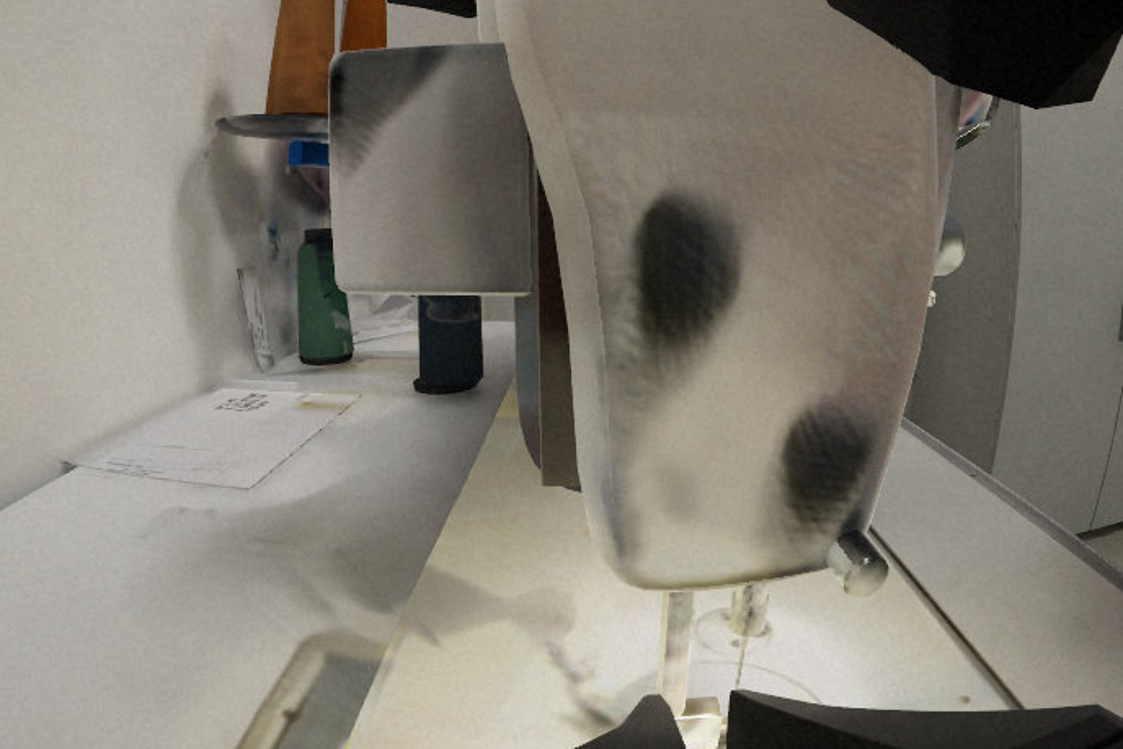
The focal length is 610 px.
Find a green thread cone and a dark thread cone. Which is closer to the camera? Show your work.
Green thread cone: pixel (314, 291), depth ~ 48.2 cm
Dark thread cone: pixel (443, 372), depth ~ 41.2 cm
Compare the depths: 41.2 < 48.2
Answer: dark thread cone
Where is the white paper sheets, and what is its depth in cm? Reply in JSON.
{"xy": [219, 418], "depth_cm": 34.0}
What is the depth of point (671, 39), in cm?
7.2
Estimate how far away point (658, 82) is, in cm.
7.2
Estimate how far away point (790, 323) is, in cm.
7.9
